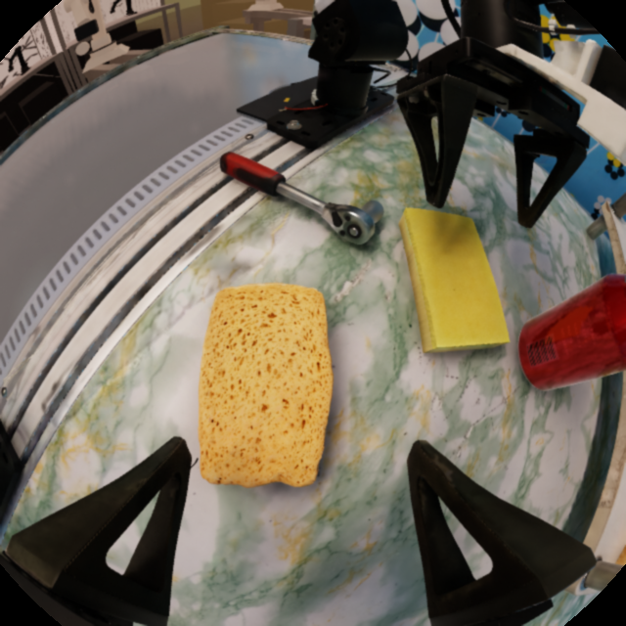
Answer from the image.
Q1. Distance from the end of the fingers to the ratchet wrench at 257,178, please.
A1. 7.9 inches.

Q2. Fingertips: closer than 4 inches to the red soda can at 583,319? Reply YES or NO.
A2. NO.

Q3. Would you say point 120,291 is left or right of the gripper?
A3. For point 120,291, it's left.

Q4. What is the lateral distance, with direction, from the gripper tips to point 544,382?
A4. About 7.3 inches to the right.

Q5. Need to know: does aligning with point 377,295 require a leftward move of the jaws? Reply YES or NO.
A5. NO.

Q6. Based on the hand-eye camera, up or down to aim at point 377,295?
A6. Up from the camera's view.

Q7. Camera-to-point 544,382 range?
A7. Around 6.2 inches.

